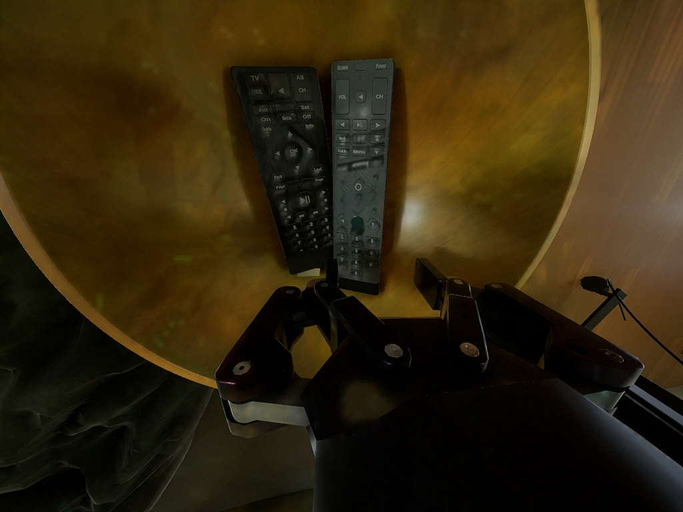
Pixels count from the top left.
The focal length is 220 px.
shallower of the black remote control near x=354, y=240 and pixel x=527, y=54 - pixel x=527, y=54
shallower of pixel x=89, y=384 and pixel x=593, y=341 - pixel x=593, y=341
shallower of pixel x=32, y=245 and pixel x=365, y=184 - pixel x=32, y=245
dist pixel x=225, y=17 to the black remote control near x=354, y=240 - 0.161 meters
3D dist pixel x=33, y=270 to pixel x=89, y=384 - 0.080 meters
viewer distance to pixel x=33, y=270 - 0.139 meters
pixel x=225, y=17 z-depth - 0.124 meters
